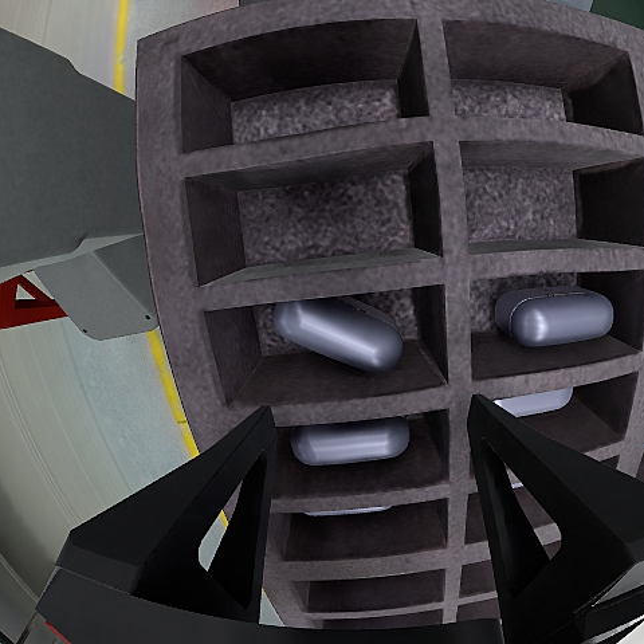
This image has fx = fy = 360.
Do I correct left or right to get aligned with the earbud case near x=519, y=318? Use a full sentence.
Relative to the end effector, the earbud case near x=519, y=318 falls on the right.
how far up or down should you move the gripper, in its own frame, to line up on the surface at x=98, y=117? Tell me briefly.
It's 0.139 meters up.
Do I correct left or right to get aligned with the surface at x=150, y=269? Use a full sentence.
Relative to the end effector, the surface at x=150, y=269 falls on the left.
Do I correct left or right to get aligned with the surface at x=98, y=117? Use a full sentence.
Relative to the end effector, the surface at x=98, y=117 falls on the left.
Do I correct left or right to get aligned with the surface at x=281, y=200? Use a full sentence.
Relative to the end effector, the surface at x=281, y=200 falls on the left.
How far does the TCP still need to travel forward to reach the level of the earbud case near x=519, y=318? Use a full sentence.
The earbud case near x=519, y=318 lies ahead of the gripper tips, along the gripper axis, by 0.050 meters.
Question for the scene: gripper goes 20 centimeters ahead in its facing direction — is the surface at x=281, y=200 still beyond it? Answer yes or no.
no
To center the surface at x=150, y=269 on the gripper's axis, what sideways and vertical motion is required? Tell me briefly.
The gripper should go 0.083 meters left and 0.042 meters up.
